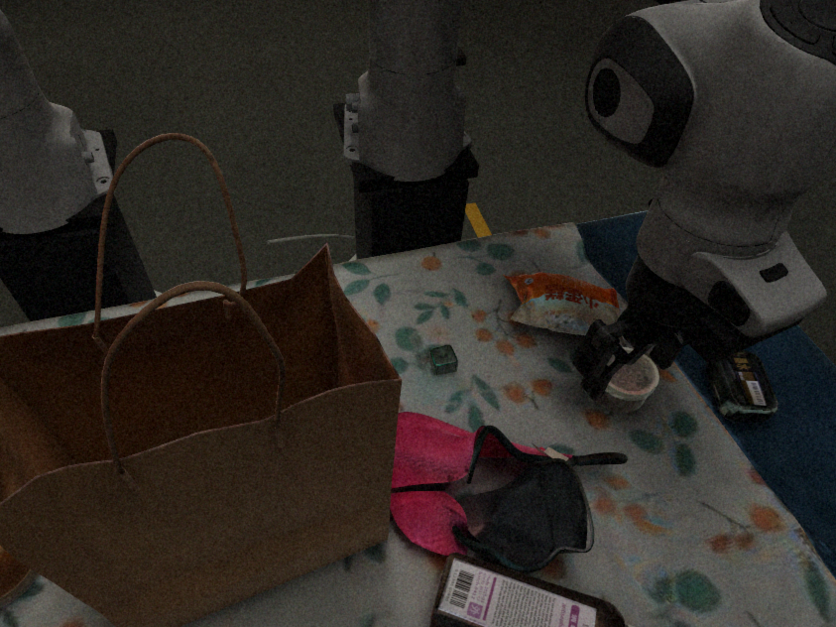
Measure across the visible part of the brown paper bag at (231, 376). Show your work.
True size ≈ 24.9 cm
Edge pixels: (56, 584), (331, 260)
Size in pixels = √((331 − 56)² + (584 − 260)²) = 425 px
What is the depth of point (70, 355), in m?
0.369
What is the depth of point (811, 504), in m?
0.540
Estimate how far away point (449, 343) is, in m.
0.653
